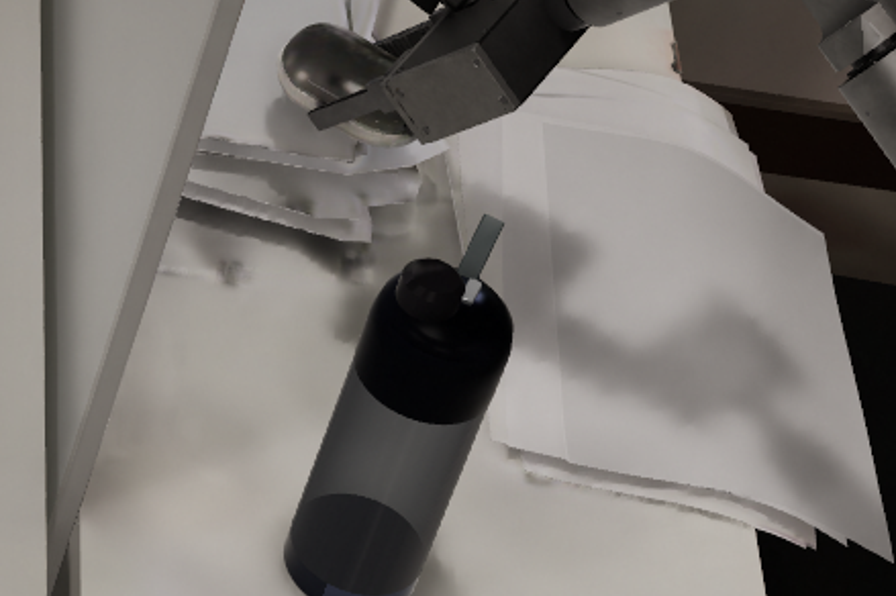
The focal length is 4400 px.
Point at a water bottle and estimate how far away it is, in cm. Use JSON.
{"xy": [345, 545], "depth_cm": 234.5}
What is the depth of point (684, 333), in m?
2.622
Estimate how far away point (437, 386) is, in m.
2.264
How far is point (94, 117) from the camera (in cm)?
248.0
